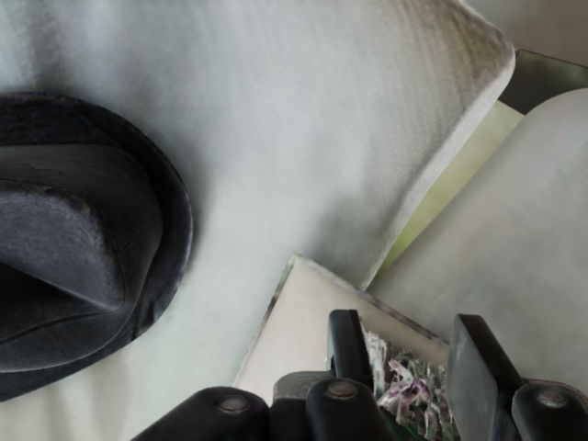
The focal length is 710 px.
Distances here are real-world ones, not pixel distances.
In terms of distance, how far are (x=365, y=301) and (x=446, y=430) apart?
0.100 meters

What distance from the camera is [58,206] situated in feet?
1.246

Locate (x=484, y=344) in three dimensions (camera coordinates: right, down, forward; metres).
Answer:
(0.040, 0.026, 0.147)

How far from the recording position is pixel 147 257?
1.450 feet

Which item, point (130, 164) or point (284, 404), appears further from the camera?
point (130, 164)

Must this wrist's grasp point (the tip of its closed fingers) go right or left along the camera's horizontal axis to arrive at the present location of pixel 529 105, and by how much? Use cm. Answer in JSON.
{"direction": "right", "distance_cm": 21.2}

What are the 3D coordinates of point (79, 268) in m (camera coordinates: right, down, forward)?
(-0.124, 0.028, 0.410)

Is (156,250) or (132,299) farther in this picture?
(156,250)

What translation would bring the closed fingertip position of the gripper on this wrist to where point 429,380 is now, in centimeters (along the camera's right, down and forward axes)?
(6.0, 7.0, 27.8)

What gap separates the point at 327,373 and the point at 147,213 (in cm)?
32.3

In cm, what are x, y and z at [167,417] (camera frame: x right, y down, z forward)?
(-2.0, 3.1, 11.1)

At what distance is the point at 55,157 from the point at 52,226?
2.14 inches

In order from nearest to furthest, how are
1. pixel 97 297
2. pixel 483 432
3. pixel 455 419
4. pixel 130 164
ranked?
pixel 483 432 → pixel 455 419 → pixel 97 297 → pixel 130 164

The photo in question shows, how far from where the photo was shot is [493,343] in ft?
0.486

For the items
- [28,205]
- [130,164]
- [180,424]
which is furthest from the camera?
[130,164]

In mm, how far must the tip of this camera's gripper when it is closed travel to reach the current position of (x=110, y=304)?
283

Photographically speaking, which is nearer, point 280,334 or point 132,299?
point 132,299

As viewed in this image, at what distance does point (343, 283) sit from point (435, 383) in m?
0.087

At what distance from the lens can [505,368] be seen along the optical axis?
13.7 cm

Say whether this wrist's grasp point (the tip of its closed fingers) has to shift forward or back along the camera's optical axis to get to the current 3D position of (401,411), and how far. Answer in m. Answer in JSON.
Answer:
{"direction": "forward", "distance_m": 0.233}

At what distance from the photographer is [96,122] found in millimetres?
464

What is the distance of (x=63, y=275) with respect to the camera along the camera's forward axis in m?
0.415

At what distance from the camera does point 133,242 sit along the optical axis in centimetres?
41.6

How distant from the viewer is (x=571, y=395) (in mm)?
123

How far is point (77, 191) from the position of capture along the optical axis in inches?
15.14

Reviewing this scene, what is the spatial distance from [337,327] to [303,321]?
31.7 cm

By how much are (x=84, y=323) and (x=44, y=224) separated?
74 mm
